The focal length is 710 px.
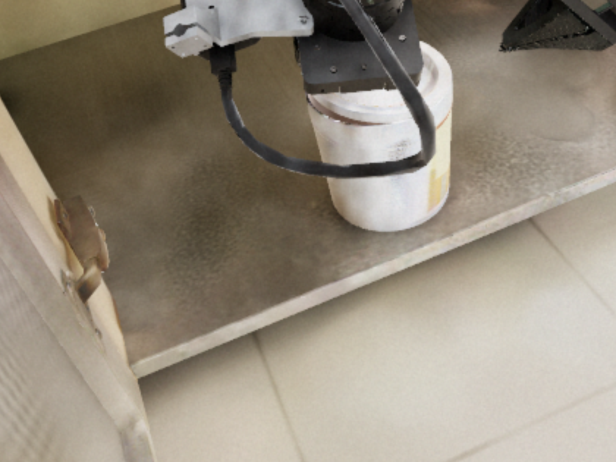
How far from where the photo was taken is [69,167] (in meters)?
0.701

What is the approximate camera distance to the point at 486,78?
2.275ft

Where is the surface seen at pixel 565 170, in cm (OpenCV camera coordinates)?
(21.8, -5.1, 59.0)

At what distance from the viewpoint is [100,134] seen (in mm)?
732

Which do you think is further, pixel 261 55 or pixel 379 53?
pixel 261 55

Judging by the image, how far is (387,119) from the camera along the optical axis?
48.6cm

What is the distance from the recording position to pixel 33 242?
0.369m

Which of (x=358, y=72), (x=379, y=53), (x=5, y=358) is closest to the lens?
(x=379, y=53)

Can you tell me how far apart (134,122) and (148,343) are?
28.6cm

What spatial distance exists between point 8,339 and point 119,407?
0.166 m

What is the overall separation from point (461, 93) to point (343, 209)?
19.8 centimetres

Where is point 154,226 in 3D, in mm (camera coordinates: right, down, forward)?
(-133, -5, 624)

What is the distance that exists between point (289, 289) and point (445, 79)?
0.648 ft

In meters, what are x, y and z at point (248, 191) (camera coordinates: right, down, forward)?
(-0.053, -0.036, 0.636)

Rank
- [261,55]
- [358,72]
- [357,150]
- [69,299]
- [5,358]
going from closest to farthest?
[5,358], [358,72], [69,299], [357,150], [261,55]

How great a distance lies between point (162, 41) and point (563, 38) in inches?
20.87

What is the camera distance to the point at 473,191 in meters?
0.591

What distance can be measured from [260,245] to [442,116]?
18.5 centimetres

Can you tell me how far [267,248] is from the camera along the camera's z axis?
585 mm

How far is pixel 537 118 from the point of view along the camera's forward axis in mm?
641

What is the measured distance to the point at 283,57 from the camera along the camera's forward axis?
0.776 m

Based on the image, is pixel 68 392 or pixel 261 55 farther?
pixel 261 55

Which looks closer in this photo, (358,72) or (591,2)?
(358,72)
